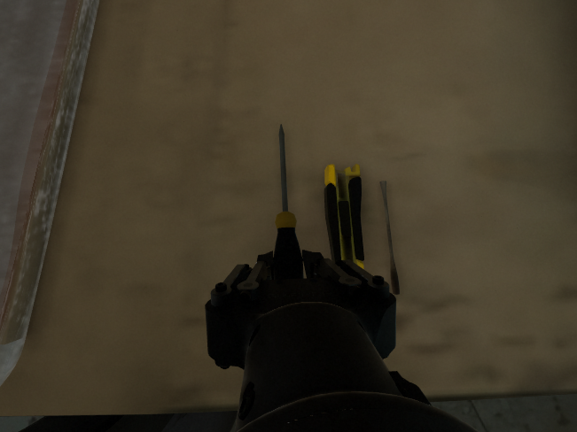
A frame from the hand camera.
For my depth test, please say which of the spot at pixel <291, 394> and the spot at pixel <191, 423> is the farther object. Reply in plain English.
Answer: The spot at pixel <191, 423>, by depth.
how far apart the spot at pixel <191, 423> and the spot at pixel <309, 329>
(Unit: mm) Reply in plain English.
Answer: 1033 millimetres or so.
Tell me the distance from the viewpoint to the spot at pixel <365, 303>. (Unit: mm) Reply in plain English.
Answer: 113 millimetres from the camera.
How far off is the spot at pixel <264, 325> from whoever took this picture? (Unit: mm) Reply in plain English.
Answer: I'd estimate 86 millimetres.
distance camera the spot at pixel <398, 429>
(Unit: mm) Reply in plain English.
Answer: Close to 34 millimetres.
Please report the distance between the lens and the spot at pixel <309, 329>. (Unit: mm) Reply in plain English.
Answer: Close to 73 millimetres.
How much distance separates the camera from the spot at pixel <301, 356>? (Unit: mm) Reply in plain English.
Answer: Maybe 64 millimetres.
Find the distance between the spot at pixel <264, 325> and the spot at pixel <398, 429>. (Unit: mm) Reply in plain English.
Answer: roughly 58 millimetres
